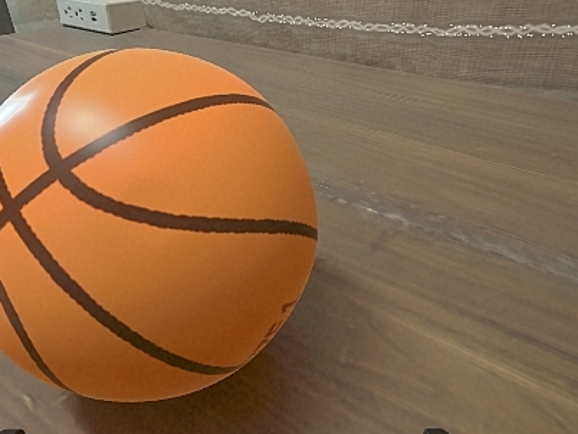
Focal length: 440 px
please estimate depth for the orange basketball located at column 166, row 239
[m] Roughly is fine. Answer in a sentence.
The orange basketball located at column 166, row 239 sits about 0.11 m away.
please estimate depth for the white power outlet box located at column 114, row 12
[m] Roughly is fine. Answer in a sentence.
The white power outlet box located at column 114, row 12 sits about 0.64 m away.
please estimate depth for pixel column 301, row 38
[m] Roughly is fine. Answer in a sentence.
Pixel column 301, row 38 sits about 0.54 m away.
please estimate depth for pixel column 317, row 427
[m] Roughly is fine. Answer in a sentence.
Pixel column 317, row 427 sits about 0.16 m away.
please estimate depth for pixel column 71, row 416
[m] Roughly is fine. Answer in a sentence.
Pixel column 71, row 416 sits about 0.16 m away.
